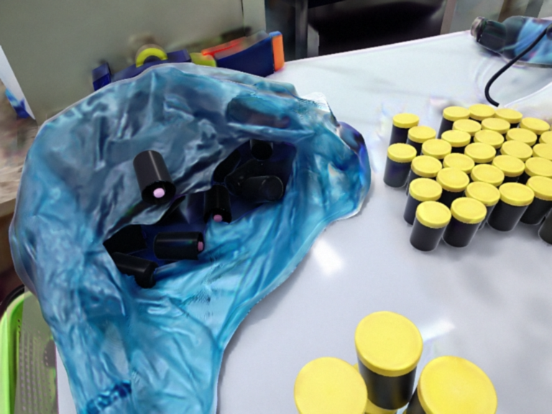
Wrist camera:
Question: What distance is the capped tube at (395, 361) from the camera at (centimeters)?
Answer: Approx. 19.7 centimeters.

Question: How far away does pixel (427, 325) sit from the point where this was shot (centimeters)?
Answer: Approx. 38.1 centimeters.

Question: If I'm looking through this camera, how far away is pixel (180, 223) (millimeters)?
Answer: Approx. 484 millimeters.

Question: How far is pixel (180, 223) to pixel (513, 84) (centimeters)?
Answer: Approx. 59.4 centimeters.

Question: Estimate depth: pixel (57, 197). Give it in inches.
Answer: Approx. 15.1 inches.

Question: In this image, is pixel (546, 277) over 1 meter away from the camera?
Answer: No.

